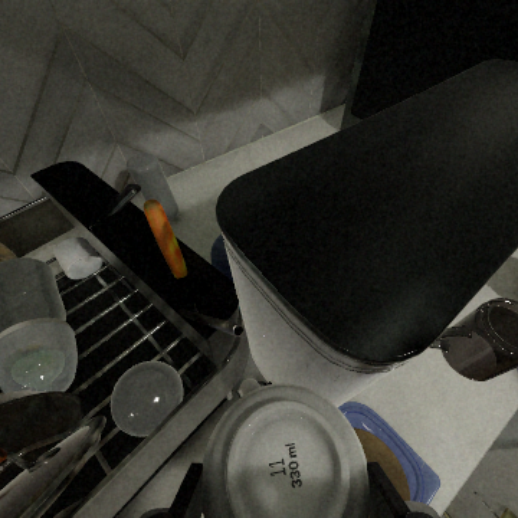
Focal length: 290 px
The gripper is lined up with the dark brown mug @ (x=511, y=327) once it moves 248 millimeters right and 61 millimeters up.
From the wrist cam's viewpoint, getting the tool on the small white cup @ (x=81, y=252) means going up.
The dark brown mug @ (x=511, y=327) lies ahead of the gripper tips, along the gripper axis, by 143 millimeters.
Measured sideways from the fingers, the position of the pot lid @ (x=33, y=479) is 161 millimeters left.
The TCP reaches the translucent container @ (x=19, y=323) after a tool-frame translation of 240 millimeters left, 69 millimeters up and 102 millimeters forward.
